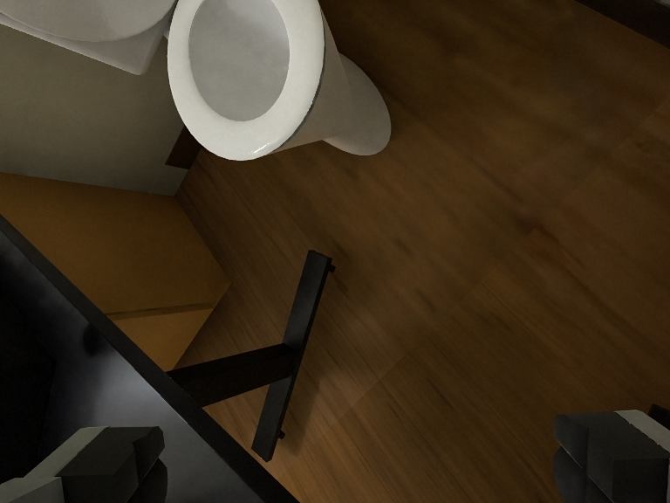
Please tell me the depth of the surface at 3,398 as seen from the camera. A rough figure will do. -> Its depth is about 0.38 meters.
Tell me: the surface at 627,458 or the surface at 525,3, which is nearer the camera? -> The surface at 627,458 is closer to the camera.
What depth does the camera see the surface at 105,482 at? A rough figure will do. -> The surface at 105,482 sits about 0.06 meters away.
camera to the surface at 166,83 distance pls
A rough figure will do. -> 1.22 meters.
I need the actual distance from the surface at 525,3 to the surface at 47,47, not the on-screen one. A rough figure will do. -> roughly 1.10 meters
